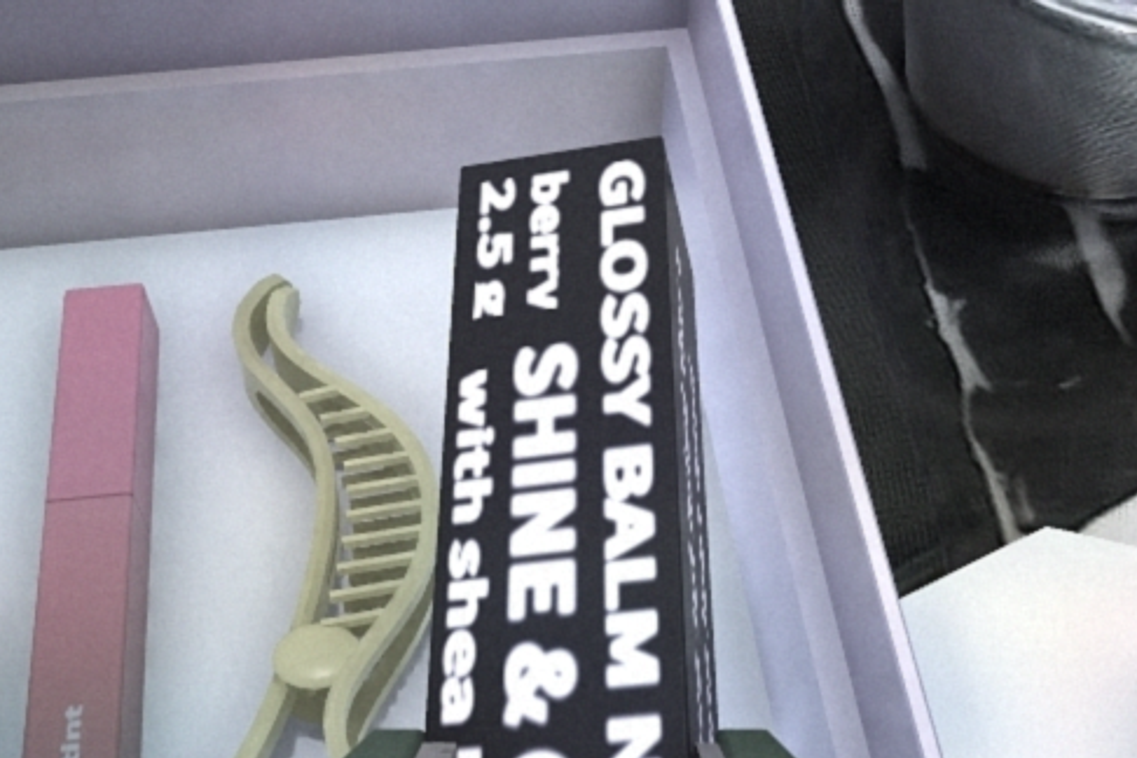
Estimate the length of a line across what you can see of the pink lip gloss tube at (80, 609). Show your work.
Real size: about 1.7 cm
Edge pixels: (35, 606), (147, 614)
Size in the image = sqrt((147 - 35)^2 + (614 - 606)^2) = 112 px
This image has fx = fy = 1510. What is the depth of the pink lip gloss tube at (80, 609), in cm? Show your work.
Distance from the camera = focal length * real size / size in the image = 1510 * 1.7 / 112 = 22.9 cm
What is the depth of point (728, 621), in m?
0.232
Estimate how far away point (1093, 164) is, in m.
0.273
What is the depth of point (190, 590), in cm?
23.5
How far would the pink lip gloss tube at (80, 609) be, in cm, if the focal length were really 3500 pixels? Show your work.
Distance from the camera = focal length * real size / size in the image = 3500 * 1.7 / 112 = 53.1 cm
